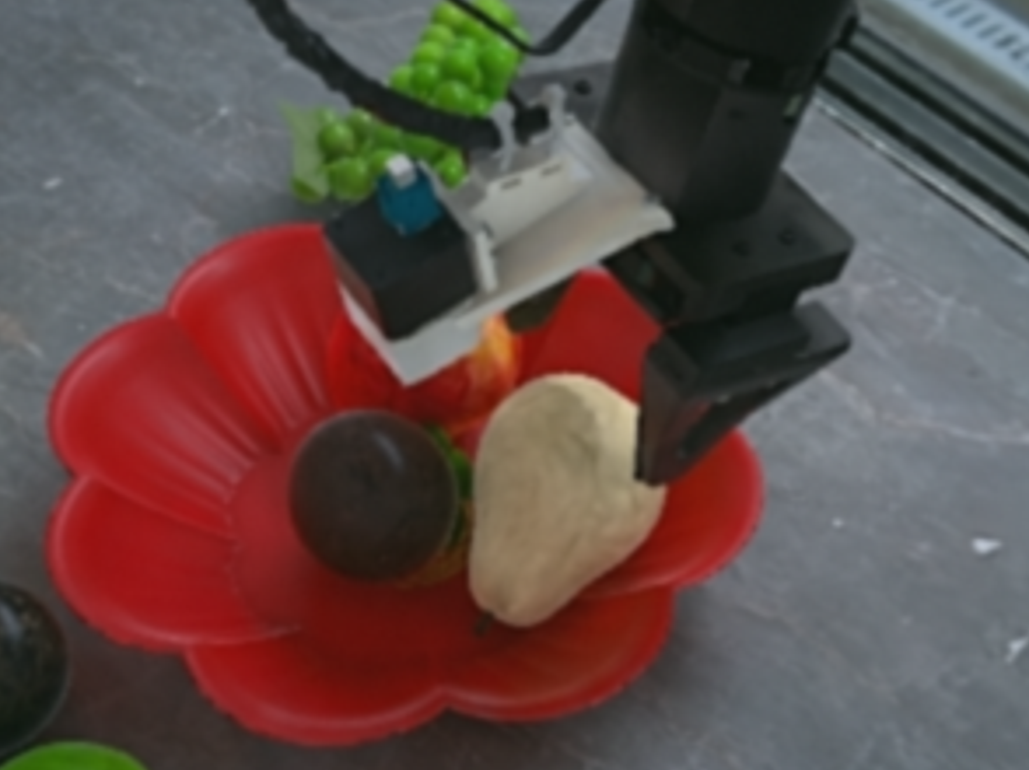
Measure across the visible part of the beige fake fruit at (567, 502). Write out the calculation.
Actual size ≈ 7.8 cm
Opposite edges: (567, 375), (567, 598)
Size in the image = 598 − 375 = 223 px
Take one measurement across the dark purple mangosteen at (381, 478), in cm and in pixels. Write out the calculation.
Actual size ≈ 6.2 cm
Opposite edges: (381, 410), (381, 587)
Size in the image = 587 − 410 = 177 px
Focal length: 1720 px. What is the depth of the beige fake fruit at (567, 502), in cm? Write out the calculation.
Depth = focal length × actual size / size in the image = 1720 × 7.8 / 223 = 60.2 cm
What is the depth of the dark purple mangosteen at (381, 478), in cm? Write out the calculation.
Depth = focal length × actual size / size in the image = 1720 × 6.2 / 177 = 60.2 cm
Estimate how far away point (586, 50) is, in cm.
85.5
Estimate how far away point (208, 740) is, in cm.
58.5
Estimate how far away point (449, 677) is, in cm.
58.3
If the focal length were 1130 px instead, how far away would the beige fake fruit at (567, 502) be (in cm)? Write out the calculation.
Depth = focal length × actual size / size in the image = 1130 × 7.8 / 223 = 39.5 cm
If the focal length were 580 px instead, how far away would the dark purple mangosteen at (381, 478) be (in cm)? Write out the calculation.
Depth = focal length × actual size / size in the image = 580 × 6.2 / 177 = 20.3 cm
